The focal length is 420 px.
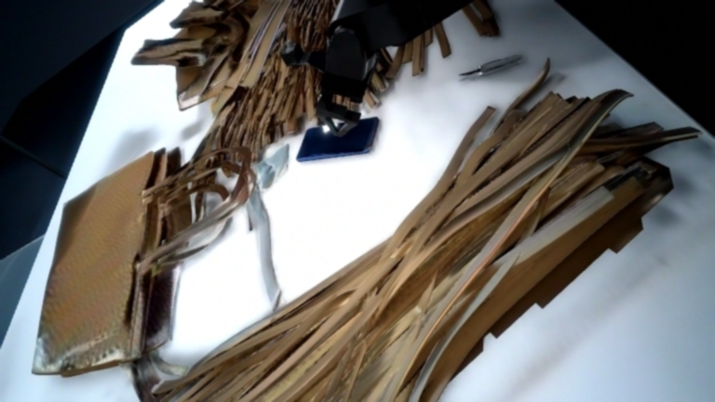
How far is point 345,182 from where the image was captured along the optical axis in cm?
73.1

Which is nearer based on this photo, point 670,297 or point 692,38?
point 670,297

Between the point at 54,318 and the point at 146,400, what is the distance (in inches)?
14.32

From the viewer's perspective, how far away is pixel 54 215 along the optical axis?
1.263 meters

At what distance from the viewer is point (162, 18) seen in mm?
1857

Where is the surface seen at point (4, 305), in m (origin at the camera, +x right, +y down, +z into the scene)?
(-1.023, 0.303, 1.219)

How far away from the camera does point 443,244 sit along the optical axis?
20.14 inches

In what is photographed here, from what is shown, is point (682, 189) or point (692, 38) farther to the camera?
point (692, 38)

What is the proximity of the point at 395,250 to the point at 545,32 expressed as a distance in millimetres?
462

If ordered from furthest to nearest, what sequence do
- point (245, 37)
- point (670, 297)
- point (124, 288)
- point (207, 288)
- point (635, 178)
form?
1. point (245, 37)
2. point (124, 288)
3. point (207, 288)
4. point (635, 178)
5. point (670, 297)

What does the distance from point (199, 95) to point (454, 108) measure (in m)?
0.679

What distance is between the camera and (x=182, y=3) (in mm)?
1835

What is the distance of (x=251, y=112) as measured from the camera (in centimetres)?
94.5

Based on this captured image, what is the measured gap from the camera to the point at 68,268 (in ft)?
3.132

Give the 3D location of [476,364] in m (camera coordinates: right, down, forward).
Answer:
(0.133, 0.183, 0.471)

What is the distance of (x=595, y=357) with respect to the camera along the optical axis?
0.421 meters

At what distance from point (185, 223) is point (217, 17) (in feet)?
1.623

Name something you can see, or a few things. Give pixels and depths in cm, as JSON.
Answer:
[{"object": "long grey strip", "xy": [265, 223], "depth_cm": 77.2}, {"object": "brown strip", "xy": [387, 268], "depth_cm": 52.0}, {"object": "thin curved strip", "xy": [531, 90], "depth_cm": 63.0}, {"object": "dark blue phone", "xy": [324, 140], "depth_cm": 80.5}]
